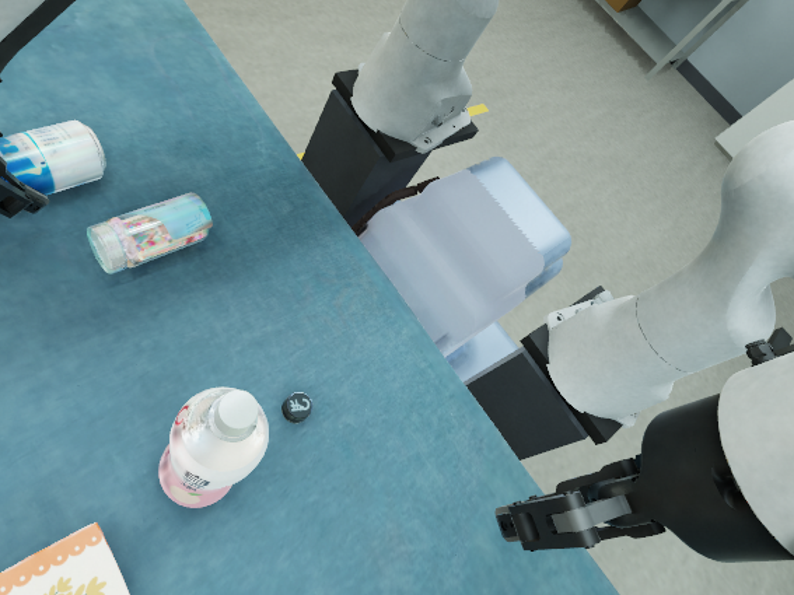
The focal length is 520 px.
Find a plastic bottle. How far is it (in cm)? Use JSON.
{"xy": [219, 429], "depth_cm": 32.9}
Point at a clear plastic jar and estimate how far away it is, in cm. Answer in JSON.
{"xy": [170, 220], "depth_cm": 54.9}
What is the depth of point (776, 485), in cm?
19.8
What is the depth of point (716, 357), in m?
0.566
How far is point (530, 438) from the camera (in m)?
0.780
